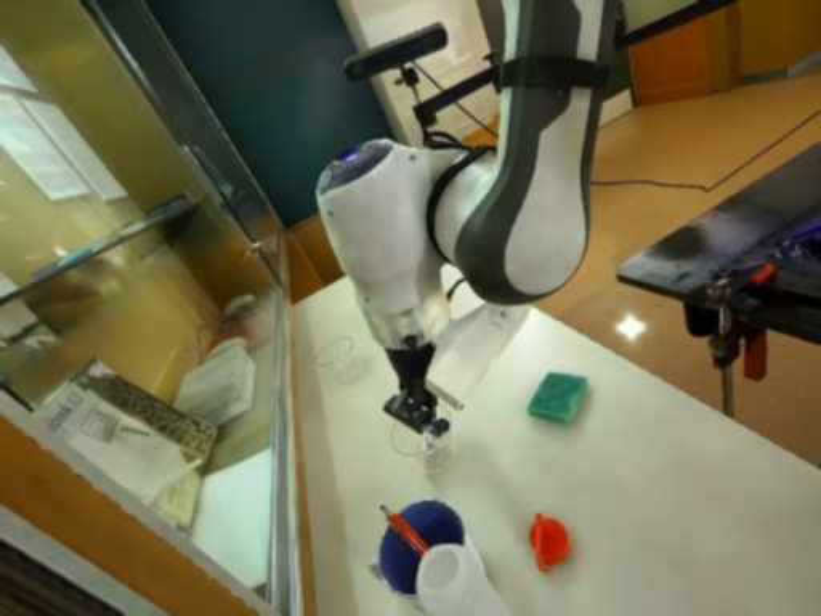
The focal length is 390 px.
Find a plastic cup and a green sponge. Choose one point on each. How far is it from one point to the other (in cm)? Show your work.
Plastic cup: pixel (331, 358), depth ≈ 91.0 cm
Green sponge: pixel (560, 392), depth ≈ 57.5 cm
Gap in the image plane ≈ 40.9 cm
Depth gap = 91.0 - 57.5 = 33.5 cm
Total distance = sqrt(gap in the image plane^2 + depth gap^2) = sqrt(40.9^2 + 33.5^2) = 52.9 cm
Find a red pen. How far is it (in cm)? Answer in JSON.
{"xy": [411, 541], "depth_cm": 41.7}
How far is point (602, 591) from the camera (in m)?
0.377
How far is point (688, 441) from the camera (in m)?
0.459
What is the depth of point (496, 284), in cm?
27.3
